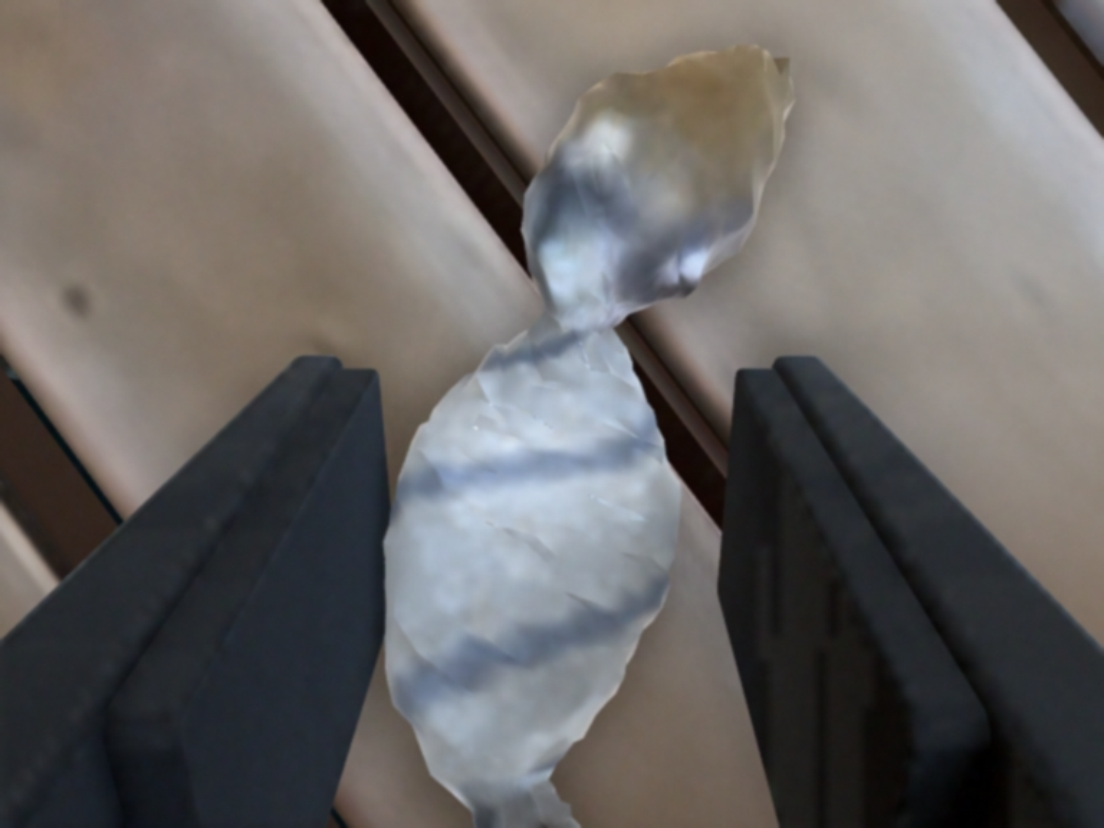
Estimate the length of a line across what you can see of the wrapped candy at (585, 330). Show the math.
True size ≈ 6.0 cm
Opposite edges: (464, 804), (652, 70)
Apparent size = sqrt((652 - 464)^2 + (804 - 70)^2) = 758 px
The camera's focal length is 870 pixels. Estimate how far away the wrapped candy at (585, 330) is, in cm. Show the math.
Distance from the camera = focal length * true size / apparent size = 870 * 6.0 / 758 = 6.9 cm
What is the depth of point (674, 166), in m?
0.07
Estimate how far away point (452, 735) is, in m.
0.07
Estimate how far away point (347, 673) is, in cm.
6.2
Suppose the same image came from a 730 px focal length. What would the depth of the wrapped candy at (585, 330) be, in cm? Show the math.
Distance from the camera = focal length * true size / apparent size = 730 * 6.0 / 758 = 5.8 cm
